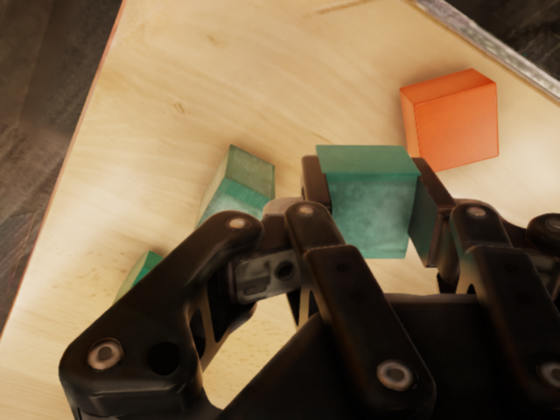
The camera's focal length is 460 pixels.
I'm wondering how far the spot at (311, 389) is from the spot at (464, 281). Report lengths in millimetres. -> I'd say 48 millimetres.
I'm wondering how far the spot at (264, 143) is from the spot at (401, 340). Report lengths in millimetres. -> I'd say 176 millimetres.
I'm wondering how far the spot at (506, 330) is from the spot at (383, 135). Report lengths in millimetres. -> I'd say 172 millimetres.
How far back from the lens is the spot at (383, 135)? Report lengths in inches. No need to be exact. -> It's 9 inches away.
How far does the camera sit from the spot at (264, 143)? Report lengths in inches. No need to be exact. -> 9 inches, roughly.
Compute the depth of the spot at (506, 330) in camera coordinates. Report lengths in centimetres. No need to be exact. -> About 8 centimetres from the camera.
